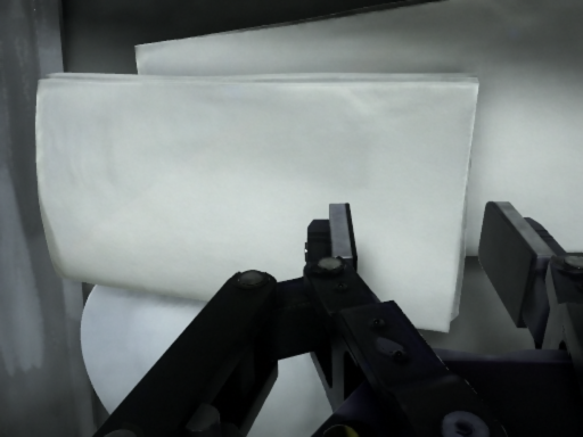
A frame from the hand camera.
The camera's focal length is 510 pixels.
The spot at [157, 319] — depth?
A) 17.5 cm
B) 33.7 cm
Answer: B
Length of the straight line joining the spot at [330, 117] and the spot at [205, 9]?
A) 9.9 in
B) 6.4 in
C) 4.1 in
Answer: C
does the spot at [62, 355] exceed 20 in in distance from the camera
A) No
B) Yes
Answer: A
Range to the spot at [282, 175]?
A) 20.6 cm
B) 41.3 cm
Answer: A
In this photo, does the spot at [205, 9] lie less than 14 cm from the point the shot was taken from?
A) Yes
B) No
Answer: B
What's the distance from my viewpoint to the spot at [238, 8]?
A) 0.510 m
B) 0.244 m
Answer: B
